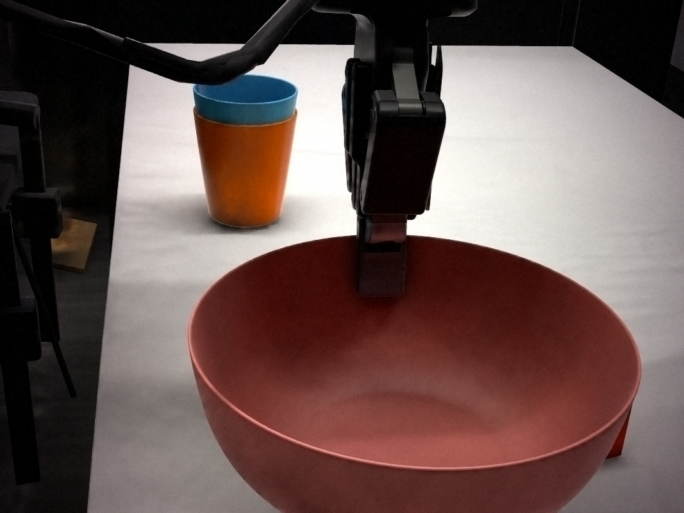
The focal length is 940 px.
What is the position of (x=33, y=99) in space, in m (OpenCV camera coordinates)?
(-0.306, -0.156, 0.937)

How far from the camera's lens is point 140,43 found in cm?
28.2

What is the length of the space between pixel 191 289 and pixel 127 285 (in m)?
0.043

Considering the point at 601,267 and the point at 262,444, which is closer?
the point at 262,444

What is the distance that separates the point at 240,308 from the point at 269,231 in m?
0.314

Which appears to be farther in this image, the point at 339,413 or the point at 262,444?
the point at 339,413

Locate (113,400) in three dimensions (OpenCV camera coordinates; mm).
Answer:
(-123, 77, 509)

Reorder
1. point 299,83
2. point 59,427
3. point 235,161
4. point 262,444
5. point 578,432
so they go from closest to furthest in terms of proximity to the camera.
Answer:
point 262,444 → point 578,432 → point 235,161 → point 299,83 → point 59,427

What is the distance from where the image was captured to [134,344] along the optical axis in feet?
1.837

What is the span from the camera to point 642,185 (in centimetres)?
84.3

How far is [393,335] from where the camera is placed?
1.449 feet

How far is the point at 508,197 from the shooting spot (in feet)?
2.622

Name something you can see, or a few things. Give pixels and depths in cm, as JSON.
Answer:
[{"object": "orange cup", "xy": [244, 170], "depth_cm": 68.4}, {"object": "blue cup", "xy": [220, 105], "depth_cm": 66.2}]

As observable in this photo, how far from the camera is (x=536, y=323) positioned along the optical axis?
41.7 centimetres

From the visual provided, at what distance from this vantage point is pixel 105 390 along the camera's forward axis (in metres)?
0.517

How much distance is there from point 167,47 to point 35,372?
130.2 centimetres

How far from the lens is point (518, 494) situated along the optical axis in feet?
0.978

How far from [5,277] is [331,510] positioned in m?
0.383
